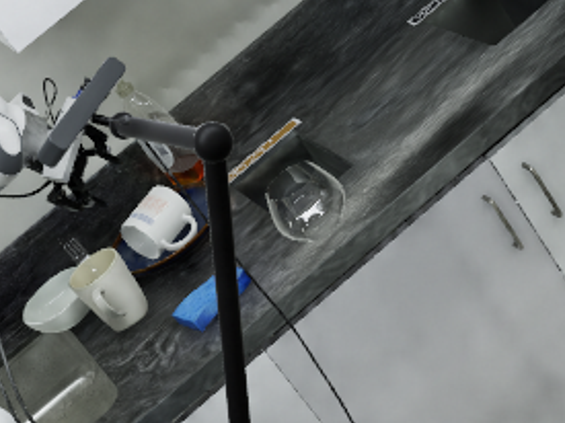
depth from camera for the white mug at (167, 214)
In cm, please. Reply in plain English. 266 centimetres or so.
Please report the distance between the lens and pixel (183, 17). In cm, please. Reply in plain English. 287 centimetres or so.
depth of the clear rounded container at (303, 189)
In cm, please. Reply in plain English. Around 239 centimetres.
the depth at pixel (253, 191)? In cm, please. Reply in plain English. 280 centimetres or so.
